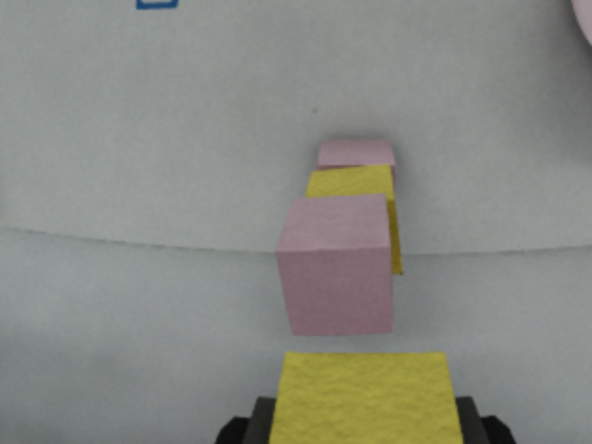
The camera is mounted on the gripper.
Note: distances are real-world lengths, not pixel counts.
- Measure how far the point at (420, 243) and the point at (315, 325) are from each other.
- Close to 12.1 centimeters.
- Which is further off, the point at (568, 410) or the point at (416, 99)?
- The point at (416, 99) is the more distant one.
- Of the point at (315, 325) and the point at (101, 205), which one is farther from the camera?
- The point at (101, 205) lies farther out.
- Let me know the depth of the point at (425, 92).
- Depth: 19.7 centimeters.
